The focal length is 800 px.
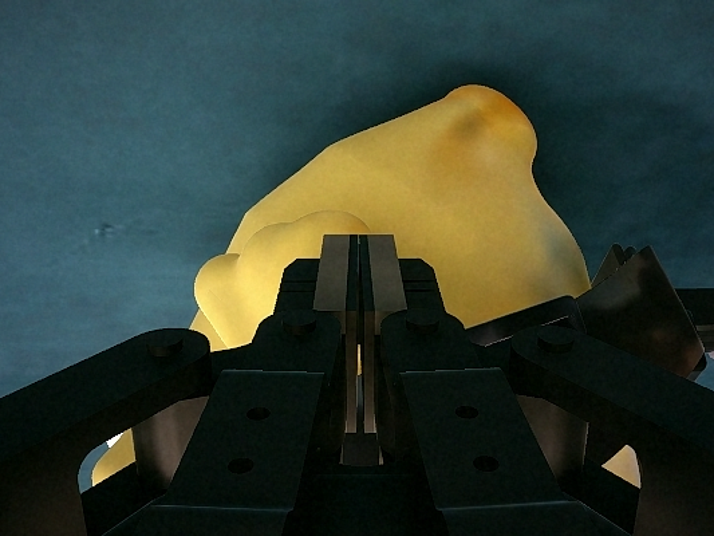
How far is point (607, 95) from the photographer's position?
0.759 feet

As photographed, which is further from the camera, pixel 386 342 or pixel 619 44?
pixel 619 44

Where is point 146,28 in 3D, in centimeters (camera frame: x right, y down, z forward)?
(-5.5, -6.2, 21.0)

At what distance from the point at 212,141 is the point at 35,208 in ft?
0.23

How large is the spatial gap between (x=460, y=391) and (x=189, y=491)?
3.2 centimetres

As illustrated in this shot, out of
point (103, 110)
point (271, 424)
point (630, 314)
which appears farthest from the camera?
point (103, 110)

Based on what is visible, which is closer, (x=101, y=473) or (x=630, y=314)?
(x=630, y=314)

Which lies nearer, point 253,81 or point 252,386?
point 252,386

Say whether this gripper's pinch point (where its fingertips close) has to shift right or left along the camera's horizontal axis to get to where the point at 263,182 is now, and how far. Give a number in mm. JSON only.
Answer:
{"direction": "left", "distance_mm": 31}

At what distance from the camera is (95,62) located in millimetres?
219

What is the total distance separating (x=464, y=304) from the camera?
0.18 meters

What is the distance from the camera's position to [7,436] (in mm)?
91

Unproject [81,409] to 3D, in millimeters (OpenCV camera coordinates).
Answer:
(-33, 17, 95)

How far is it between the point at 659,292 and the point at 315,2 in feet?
0.37

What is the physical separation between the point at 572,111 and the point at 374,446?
0.410 feet

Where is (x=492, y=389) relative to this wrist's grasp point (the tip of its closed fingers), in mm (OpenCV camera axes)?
(15, 9, -64)

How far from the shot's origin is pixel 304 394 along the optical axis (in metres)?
0.09

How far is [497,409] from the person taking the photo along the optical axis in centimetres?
8.6

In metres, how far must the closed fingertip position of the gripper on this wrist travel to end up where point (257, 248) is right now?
0.04

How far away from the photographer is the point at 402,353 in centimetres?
10.8

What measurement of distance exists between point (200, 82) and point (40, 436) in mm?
153

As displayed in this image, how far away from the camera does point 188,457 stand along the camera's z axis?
0.08 meters

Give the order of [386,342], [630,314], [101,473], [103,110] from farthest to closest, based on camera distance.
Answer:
[103,110] → [101,473] → [630,314] → [386,342]

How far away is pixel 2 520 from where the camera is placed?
8.8 cm

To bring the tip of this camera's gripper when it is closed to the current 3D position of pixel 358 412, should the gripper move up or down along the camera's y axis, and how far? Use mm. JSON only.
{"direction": "down", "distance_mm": 25}

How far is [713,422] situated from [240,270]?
11.6 centimetres

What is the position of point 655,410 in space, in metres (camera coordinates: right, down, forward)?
(0.035, 0.017, 0.094)
